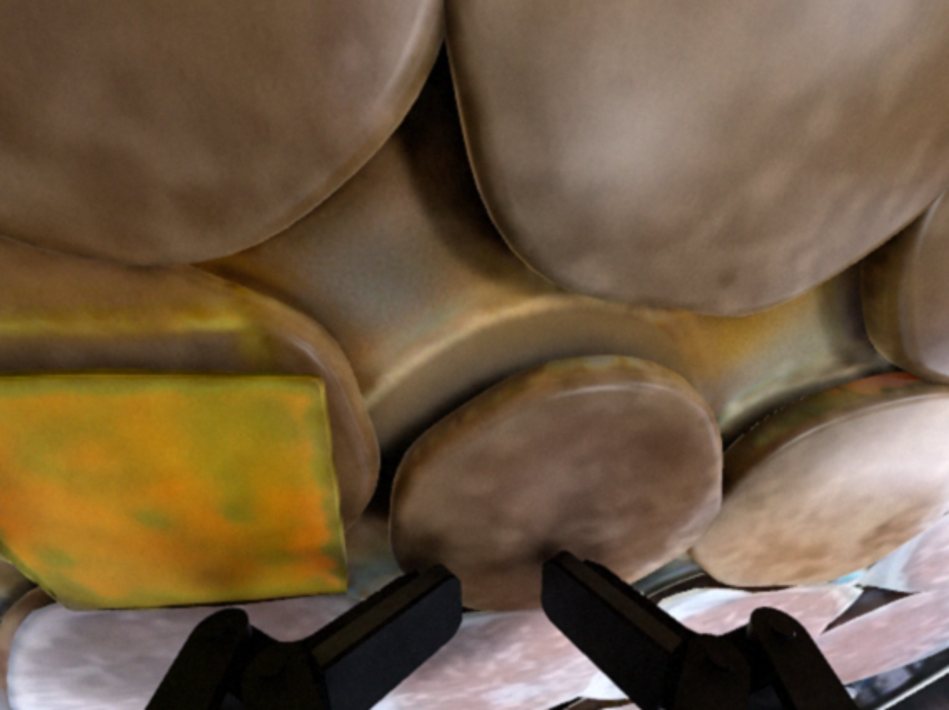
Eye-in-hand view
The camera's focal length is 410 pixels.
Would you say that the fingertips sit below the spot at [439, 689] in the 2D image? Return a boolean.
false

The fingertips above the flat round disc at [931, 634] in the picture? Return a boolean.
true

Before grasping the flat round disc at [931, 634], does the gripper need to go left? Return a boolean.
false

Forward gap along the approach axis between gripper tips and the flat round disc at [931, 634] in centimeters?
4.8 centimetres

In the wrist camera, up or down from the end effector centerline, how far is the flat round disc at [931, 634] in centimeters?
down by 10.9 centimetres

